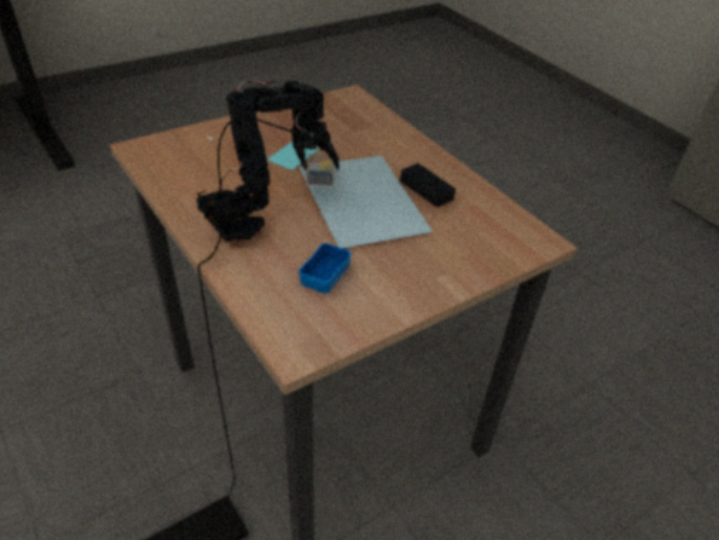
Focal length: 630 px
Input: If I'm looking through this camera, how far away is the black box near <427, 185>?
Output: About 1.34 m from the camera.
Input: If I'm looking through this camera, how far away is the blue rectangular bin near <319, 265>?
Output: About 1.18 m from the camera.
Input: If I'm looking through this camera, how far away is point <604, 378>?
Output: About 1.98 m from the camera.
